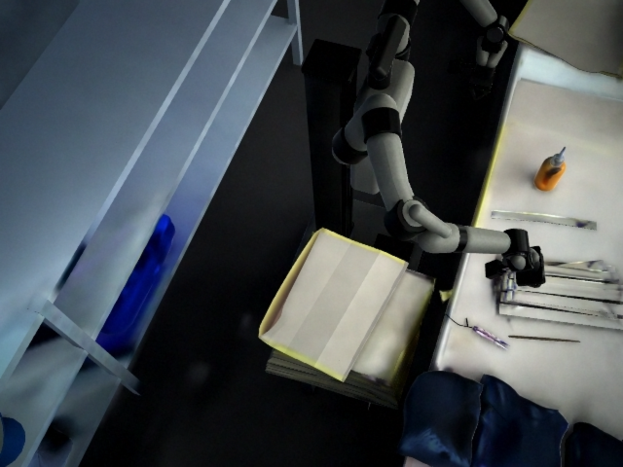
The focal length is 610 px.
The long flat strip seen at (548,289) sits 1.7 m from the camera.
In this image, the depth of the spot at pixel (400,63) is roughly 1.6 m.
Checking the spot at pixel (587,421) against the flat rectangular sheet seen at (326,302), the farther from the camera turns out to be the flat rectangular sheet seen at (326,302).
